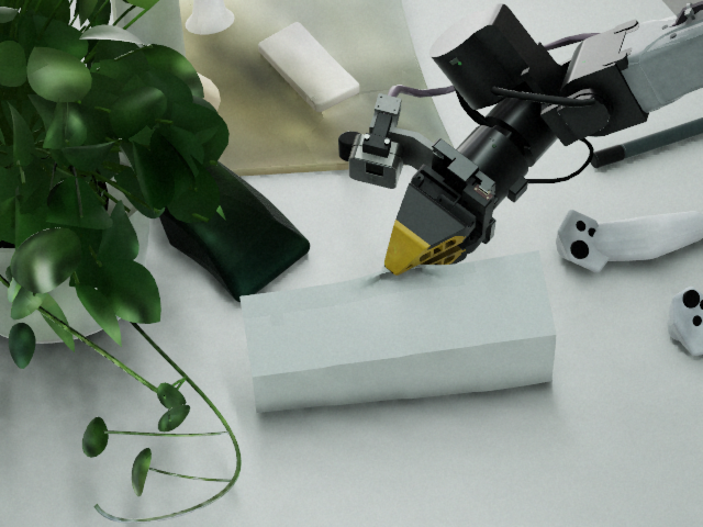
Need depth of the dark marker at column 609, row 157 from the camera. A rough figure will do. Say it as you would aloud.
two hundred six centimetres

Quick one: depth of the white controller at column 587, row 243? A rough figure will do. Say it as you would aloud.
one hundred ninety-three centimetres

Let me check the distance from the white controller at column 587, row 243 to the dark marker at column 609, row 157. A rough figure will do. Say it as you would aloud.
fifteen centimetres

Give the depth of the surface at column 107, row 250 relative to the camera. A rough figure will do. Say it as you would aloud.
one hundred seventy-five centimetres

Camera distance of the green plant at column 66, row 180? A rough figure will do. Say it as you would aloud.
one hundred seventy-three centimetres

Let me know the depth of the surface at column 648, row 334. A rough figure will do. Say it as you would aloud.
one hundred eighty-seven centimetres

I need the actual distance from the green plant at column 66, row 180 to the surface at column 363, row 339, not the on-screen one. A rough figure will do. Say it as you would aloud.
twenty-six centimetres

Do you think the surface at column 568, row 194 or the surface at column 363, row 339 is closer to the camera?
the surface at column 363, row 339

